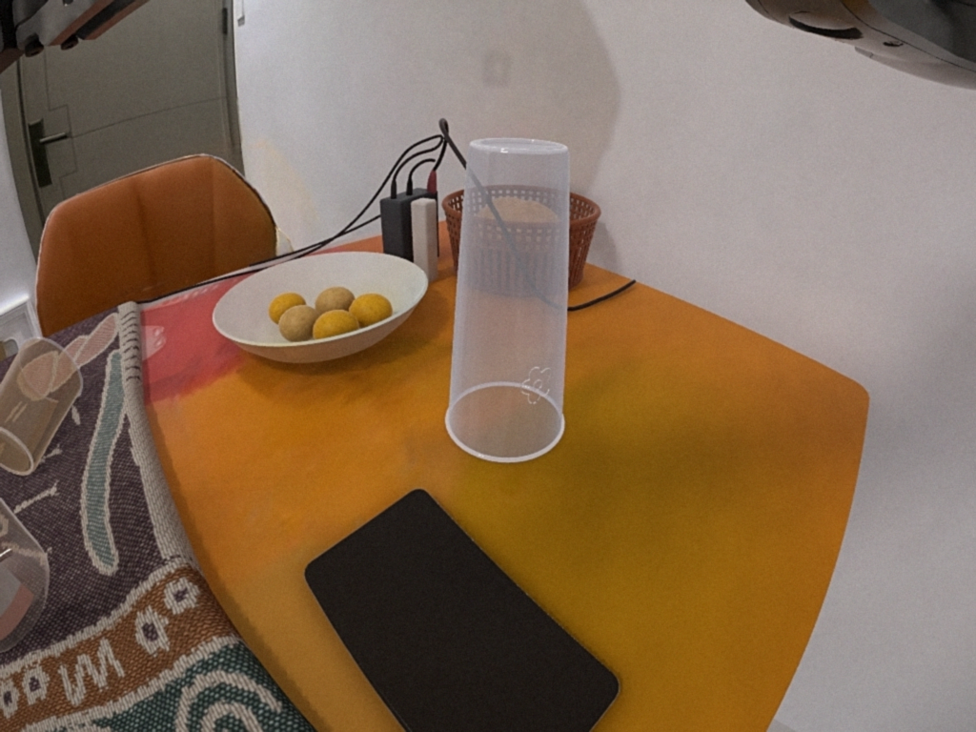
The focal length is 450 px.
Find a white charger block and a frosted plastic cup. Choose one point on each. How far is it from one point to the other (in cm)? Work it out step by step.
White charger block: pixel (421, 211), depth ≈ 43.2 cm
Frosted plastic cup: pixel (485, 386), depth ≈ 24.8 cm
Difference in the image plane ≈ 17.8 cm
Depth difference = 43.2 − 24.8 = 18.4 cm
Total distance = √(difference in the image plane² + depth difference²) = √(17.8² + 18.4²) = 25.6 cm
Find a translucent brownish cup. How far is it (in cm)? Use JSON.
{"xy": [23, 440], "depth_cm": 19.2}
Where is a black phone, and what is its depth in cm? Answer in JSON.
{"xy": [396, 597], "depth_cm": 18.6}
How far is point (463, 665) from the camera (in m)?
0.16
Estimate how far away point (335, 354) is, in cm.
33.7
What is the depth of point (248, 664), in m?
0.14
